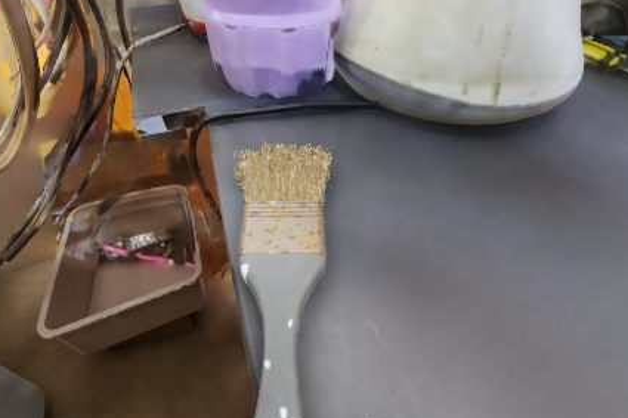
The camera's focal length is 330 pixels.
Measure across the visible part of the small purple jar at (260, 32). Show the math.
Real size ~ 9.8 cm
Opposite edges: (207, 31), (335, 34)
Apparent size = sqrt((335 - 207)**2 + (34 - 31)**2) = 128 px
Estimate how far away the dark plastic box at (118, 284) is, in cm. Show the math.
Real size ~ 22.5 cm
Opposite edges: (97, 201), (131, 336)
Apparent size = sqrt((131 - 97)**2 + (336 - 201)**2) = 139 px
Distance from the camera = focal length * real size / apparent size = 330 * 22.5 / 139 = 53.4 cm
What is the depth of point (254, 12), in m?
0.218
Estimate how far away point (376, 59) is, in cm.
22.7
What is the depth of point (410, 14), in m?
0.220
